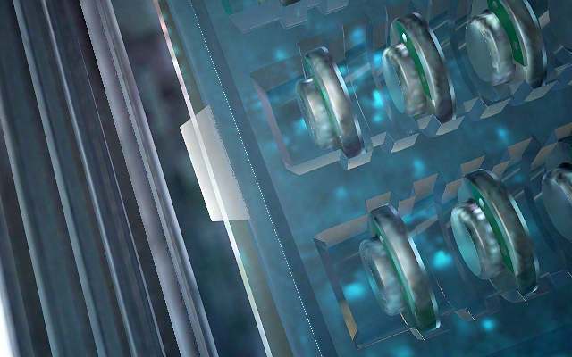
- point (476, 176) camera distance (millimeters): 163
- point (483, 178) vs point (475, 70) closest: point (483, 178)
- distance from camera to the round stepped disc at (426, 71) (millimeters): 165
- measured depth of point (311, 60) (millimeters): 171
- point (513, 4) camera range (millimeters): 168
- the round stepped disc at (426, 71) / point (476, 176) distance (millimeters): 29
